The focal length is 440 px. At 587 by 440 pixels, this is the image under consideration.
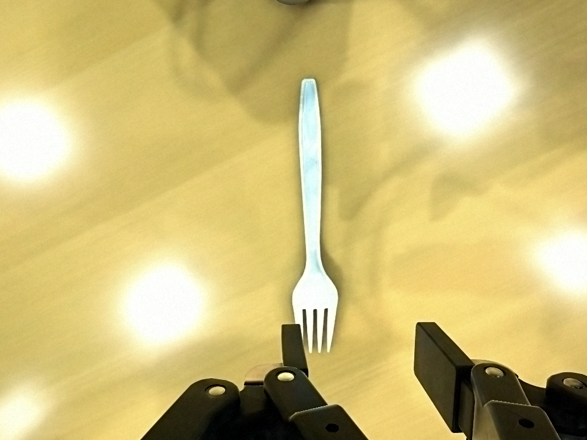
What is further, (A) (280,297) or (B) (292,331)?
(A) (280,297)

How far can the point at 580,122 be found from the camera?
24.3cm

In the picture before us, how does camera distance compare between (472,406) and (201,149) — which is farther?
(201,149)

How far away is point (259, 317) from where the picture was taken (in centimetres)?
26.3

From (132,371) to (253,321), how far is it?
0.269 ft

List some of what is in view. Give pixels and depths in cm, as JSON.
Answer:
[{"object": "utensil", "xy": [319, 288], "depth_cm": 24.3}]

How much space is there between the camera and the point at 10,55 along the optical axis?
0.756 ft

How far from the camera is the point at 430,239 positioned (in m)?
0.26

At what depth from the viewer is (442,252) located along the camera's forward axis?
0.843ft

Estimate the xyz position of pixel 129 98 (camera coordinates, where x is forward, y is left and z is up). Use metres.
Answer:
(0.236, 0.089, 0.066)

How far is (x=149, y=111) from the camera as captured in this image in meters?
0.24

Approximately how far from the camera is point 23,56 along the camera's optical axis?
0.757ft

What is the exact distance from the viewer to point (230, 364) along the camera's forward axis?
269 mm

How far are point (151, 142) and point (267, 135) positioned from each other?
6.4cm

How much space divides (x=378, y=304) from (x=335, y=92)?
12.6 centimetres

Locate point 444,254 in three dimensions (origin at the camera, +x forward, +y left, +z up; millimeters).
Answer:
(257, -89, -20)

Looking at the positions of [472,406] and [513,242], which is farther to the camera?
[513,242]

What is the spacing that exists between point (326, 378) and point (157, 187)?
0.507 feet
